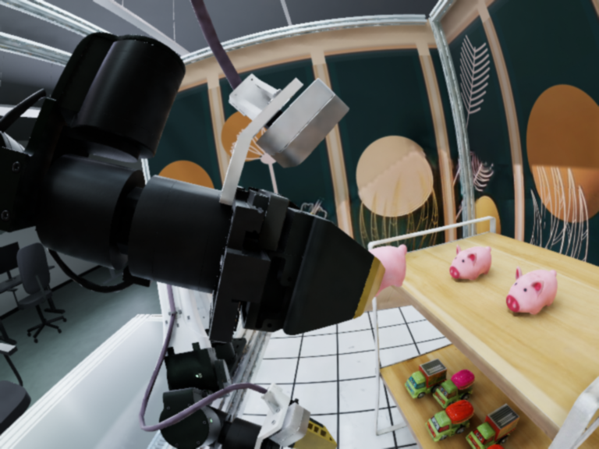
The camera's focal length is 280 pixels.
Straight-line distance, the green toy truck located at (x=435, y=427) to pixel (x=560, y=234): 47 centimetres.
Out of the green toy truck located at (x=435, y=427) and pixel (x=338, y=290), closest to the camera is pixel (x=338, y=290).
The estimated depth of the pink pig toy located at (x=536, y=282) from the camera is 14 centimetres.
Measured from the camera, pixel (x=343, y=305) is 14 centimetres away.
From the look of it, pixel (x=274, y=298) is 14 centimetres from the camera.
From the look of it, pixel (x=408, y=419) is 26 centimetres from the camera.
